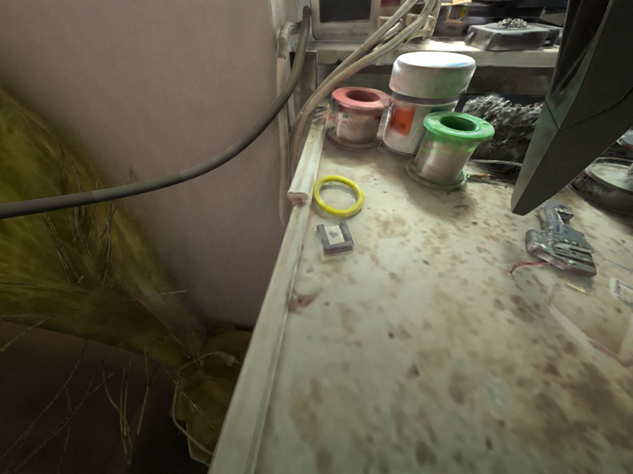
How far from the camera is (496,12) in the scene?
0.15 metres

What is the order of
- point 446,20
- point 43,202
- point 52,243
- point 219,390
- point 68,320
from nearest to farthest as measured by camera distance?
point 43,202
point 446,20
point 52,243
point 68,320
point 219,390

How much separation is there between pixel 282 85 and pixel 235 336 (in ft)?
1.76

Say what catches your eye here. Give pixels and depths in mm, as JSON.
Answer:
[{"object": "green solder spool", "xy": [454, 137], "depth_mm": 87}, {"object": "pink solder spool", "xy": [355, 103], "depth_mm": 111}, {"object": "dark grey cable", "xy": [201, 170], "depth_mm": 129}, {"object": "greyish cables", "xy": [358, 56], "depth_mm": 124}, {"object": "yellow-green broom", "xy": [76, 251], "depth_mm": 200}]

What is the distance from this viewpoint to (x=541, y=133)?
0.06 meters

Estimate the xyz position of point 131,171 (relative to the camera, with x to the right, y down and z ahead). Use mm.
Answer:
(-182, -65, 206)

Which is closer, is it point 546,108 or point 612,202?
point 546,108

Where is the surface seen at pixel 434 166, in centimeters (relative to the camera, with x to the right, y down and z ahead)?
(5.7, -3.4, 10.1)

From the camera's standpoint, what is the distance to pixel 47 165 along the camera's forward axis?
176 mm

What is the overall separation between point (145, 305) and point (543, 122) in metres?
0.41

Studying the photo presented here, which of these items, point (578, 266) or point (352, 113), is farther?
point (352, 113)

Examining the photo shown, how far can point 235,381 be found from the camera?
43.6 centimetres

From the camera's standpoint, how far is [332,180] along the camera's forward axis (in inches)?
4.02

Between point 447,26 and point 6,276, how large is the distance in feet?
1.31

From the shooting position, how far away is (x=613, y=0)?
3.4 centimetres

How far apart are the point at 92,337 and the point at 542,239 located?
0.41 meters

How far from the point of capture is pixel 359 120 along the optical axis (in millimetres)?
117

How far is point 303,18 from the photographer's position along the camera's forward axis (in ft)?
0.48
